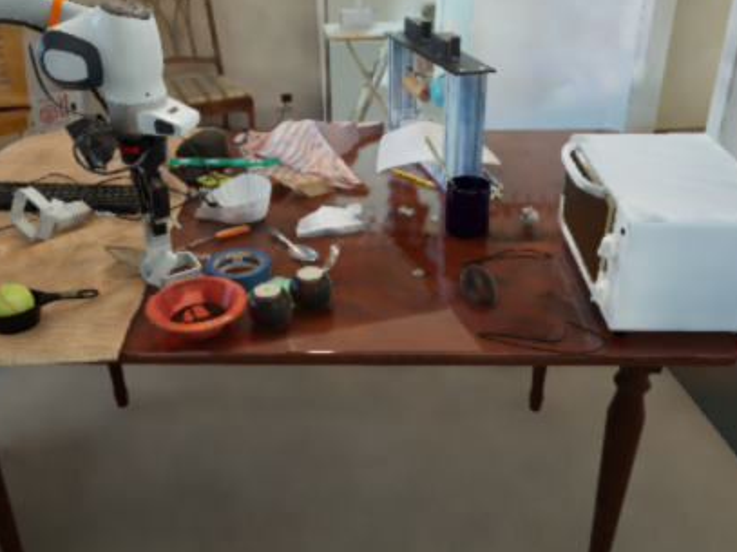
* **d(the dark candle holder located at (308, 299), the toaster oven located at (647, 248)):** 19.5 inches
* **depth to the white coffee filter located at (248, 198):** 59.0 inches
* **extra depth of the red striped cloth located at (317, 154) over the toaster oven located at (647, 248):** 25.4 inches
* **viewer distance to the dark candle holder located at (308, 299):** 45.0 inches
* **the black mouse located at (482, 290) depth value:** 46.4 inches
